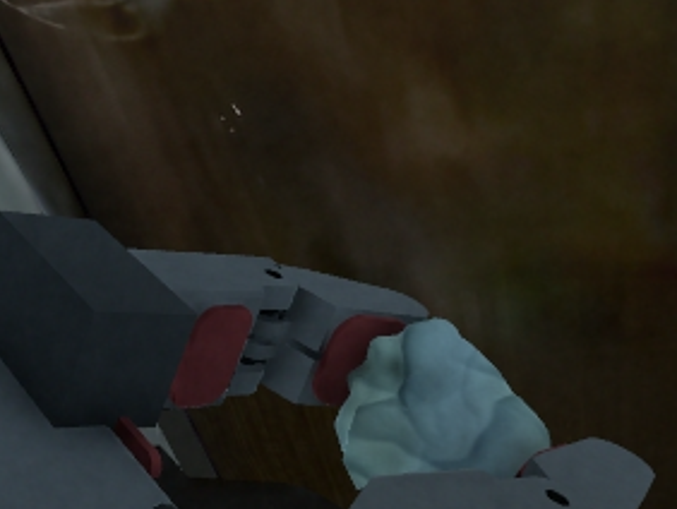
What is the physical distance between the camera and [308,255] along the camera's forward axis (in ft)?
2.909

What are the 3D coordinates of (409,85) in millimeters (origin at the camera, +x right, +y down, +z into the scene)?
(52, -125, 750)

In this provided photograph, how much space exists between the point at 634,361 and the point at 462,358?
71.3cm

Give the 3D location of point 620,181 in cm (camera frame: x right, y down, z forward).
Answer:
(22.0, -5.8, 80.9)

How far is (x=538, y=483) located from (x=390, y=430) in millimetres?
64

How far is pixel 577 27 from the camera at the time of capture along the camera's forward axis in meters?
0.709

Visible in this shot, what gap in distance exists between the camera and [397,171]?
812 millimetres

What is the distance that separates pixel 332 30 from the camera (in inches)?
28.23

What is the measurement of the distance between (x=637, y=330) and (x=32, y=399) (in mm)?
827

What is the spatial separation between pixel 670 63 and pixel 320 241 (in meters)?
0.314

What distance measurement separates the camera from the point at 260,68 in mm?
744

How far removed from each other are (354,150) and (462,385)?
1.692 feet

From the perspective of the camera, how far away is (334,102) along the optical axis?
76.3cm

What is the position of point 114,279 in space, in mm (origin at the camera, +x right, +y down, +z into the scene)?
(-41, 5, 181)

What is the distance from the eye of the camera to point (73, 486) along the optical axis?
0.158 metres

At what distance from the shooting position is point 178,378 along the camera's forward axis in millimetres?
268

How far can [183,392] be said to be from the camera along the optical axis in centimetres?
27.1

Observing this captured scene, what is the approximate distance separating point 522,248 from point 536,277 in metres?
0.039
